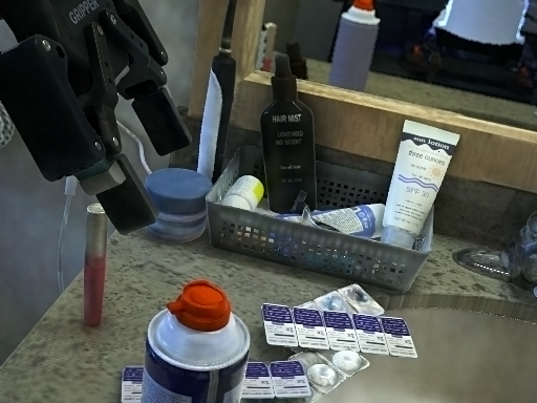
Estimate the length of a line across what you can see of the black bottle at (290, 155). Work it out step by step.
Real span ≈ 5.8 cm
Edges: (263, 158), (314, 154)
Span in pixels = √((314 - 263)² + (158 - 154)²) = 51 px
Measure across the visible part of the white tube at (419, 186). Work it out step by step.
Real span ≈ 5.1 cm
Edges: (391, 180), (438, 191)
Span in pixels = √((438 - 391)² + (191 - 180)²) = 48 px
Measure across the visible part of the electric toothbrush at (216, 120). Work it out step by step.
Real span ≈ 2.8 cm
Edges: (203, 118), (229, 122)
Span in pixels = √((229 - 203)² + (122 - 118)²) = 26 px
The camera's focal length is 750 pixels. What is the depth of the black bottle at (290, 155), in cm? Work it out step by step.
Distance = focal length · real span / span in pixels = 750 · 5.8 / 51 = 85.3 cm
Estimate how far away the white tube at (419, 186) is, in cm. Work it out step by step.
Distance = focal length · real span / span in pixels = 750 · 5.1 / 48 = 79.7 cm
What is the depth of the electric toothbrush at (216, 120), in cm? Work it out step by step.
Distance = focal length · real span / span in pixels = 750 · 2.8 / 26 = 80.8 cm
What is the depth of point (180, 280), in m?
0.724
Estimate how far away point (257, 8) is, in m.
0.813
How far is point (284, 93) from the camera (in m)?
0.811
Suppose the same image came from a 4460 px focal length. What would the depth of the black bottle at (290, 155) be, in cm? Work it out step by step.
Distance = focal length · real span / span in pixels = 4460 · 5.8 / 51 = 507.2 cm
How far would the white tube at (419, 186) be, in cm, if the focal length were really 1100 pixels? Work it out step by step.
Distance = focal length · real span / span in pixels = 1100 · 5.1 / 48 = 116.9 cm
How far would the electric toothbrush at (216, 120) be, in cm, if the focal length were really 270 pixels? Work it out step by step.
Distance = focal length · real span / span in pixels = 270 · 2.8 / 26 = 29.1 cm
